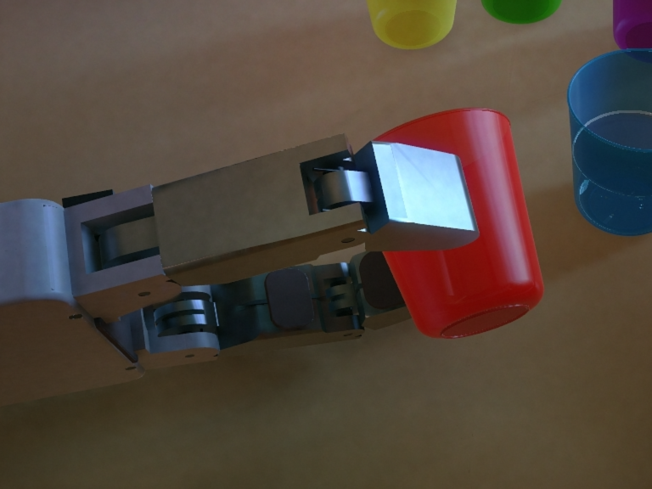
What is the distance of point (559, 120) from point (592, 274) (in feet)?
0.405

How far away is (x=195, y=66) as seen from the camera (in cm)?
67.2

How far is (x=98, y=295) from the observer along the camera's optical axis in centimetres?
34.5

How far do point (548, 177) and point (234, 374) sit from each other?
0.735 feet

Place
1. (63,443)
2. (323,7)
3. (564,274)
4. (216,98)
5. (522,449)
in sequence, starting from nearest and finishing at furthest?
(522,449)
(63,443)
(564,274)
(216,98)
(323,7)

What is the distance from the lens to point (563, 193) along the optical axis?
55.9 centimetres

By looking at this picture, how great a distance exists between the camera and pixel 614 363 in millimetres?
483

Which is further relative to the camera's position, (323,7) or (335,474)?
(323,7)

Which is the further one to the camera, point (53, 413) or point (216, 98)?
point (216, 98)

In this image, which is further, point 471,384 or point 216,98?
point 216,98

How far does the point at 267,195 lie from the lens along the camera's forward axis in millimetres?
337

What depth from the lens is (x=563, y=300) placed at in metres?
0.510

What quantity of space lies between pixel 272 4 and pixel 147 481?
0.387m

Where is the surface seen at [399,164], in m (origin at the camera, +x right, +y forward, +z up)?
(0.027, 0.348, 0.030)

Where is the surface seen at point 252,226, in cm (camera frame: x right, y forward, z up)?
(-2.6, 33.5, 0.7)

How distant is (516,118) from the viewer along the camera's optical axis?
0.603 metres

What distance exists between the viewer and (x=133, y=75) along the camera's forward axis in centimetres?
67.4

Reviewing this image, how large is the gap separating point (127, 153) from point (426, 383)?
26.4cm

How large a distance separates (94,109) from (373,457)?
333 millimetres

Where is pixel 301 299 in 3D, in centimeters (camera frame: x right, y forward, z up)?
(-1.2, 45.9, -2.7)

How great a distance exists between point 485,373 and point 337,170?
188mm

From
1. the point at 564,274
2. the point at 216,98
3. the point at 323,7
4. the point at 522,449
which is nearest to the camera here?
the point at 522,449

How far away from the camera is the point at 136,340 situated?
42.9cm
